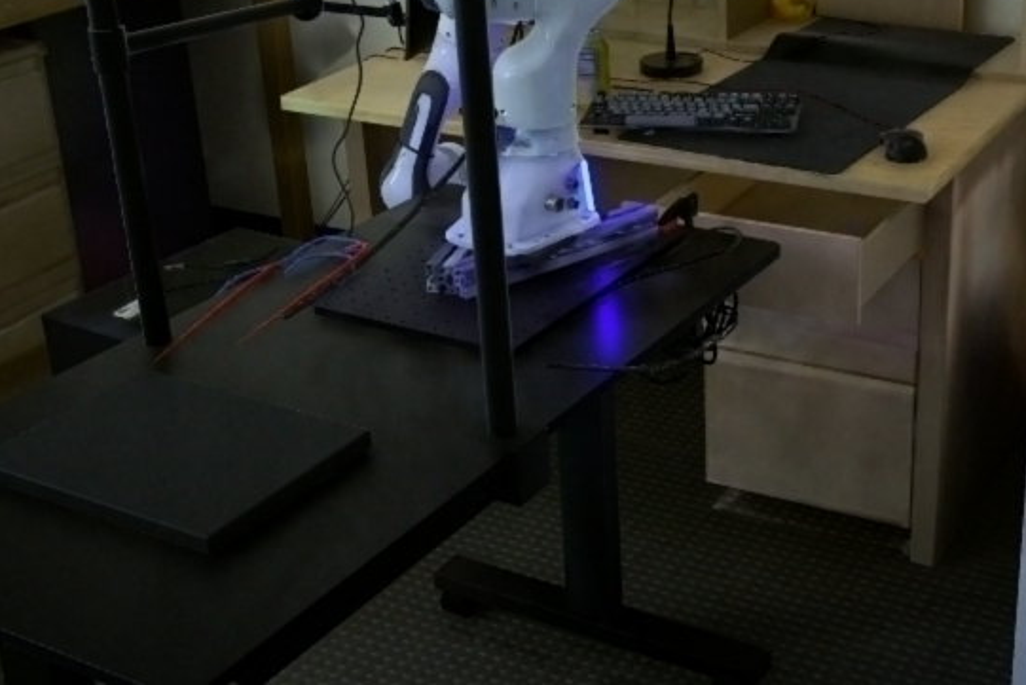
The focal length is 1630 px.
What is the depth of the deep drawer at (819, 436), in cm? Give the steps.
Physical size ~ 39.3 cm
Edge pixels: (705, 415), (914, 455)
Size in pixels = sqrt((914 - 705)**2 + (455 - 415)**2) = 213 px
Distance = focal length * physical size / size in pixels = 1630 * 39.3 / 213 = 300.7 cm
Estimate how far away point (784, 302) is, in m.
2.48
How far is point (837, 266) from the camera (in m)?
2.41
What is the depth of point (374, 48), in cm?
393.7
